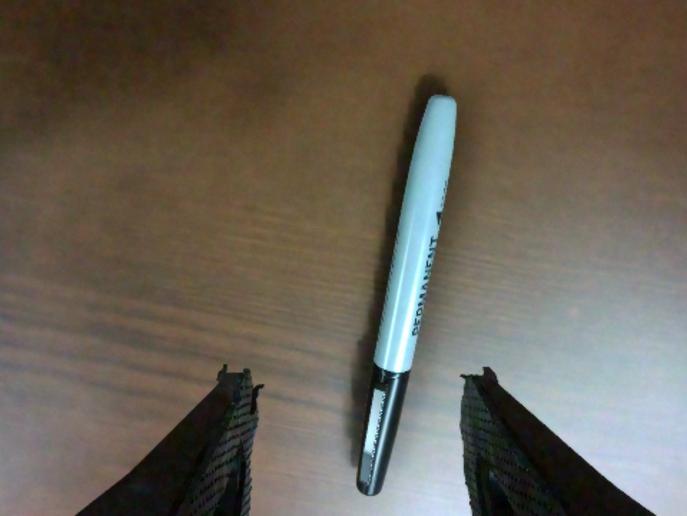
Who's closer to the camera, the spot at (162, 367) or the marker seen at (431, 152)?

marker seen at (431, 152)

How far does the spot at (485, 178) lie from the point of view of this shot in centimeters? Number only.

16.4

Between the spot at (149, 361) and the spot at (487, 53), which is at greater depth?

spot at (149, 361)

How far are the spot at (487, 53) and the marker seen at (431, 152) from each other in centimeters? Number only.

3.5

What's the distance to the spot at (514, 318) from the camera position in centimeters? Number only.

17.5

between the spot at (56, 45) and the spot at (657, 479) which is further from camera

spot at (657, 479)

